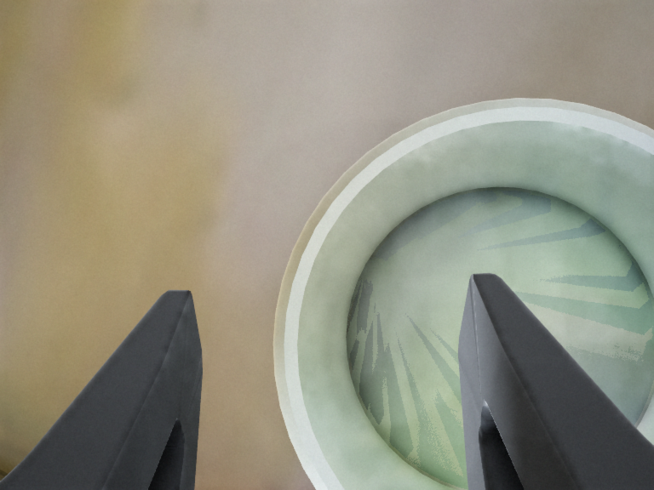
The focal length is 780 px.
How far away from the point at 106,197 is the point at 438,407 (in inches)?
5.67

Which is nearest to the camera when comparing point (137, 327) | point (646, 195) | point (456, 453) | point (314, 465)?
point (137, 327)

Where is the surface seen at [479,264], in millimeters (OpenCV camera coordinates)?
(52, 7, 264)

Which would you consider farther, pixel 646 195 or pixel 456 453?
pixel 456 453

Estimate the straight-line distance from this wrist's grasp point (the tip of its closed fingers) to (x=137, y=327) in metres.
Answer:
0.024

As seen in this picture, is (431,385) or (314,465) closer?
(314,465)

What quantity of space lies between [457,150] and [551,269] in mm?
65

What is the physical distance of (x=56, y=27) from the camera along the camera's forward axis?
0.992ft

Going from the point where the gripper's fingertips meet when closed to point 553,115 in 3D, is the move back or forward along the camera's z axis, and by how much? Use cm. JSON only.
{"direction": "forward", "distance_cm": 7.1}

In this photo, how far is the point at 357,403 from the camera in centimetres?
26.2

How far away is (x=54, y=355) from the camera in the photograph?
0.948ft

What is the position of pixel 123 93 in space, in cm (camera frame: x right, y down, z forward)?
(-7.7, -5.8, 29.5)

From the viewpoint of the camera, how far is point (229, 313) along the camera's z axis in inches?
11.01

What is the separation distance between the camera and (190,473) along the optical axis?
9.1 centimetres

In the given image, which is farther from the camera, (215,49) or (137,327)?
(215,49)

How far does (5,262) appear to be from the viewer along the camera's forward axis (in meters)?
0.296

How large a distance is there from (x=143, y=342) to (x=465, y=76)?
0.218 metres

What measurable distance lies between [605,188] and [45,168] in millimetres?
202

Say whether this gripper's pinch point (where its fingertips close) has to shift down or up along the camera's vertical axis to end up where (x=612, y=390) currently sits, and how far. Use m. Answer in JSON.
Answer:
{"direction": "down", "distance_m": 0.039}

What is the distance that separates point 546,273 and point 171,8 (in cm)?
16.9

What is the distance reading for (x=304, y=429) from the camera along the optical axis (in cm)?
16.8

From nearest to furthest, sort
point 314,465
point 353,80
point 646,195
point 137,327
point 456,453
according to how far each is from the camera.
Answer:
point 137,327
point 314,465
point 646,195
point 456,453
point 353,80

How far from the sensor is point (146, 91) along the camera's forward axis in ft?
0.963

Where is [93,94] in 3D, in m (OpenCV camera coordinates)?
(-0.089, -0.057, 0.297)

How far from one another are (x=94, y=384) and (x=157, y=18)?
249 mm

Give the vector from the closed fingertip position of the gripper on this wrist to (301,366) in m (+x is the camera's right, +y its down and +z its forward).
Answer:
(-0.007, 0.024, 0.112)

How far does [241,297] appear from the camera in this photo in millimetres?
279
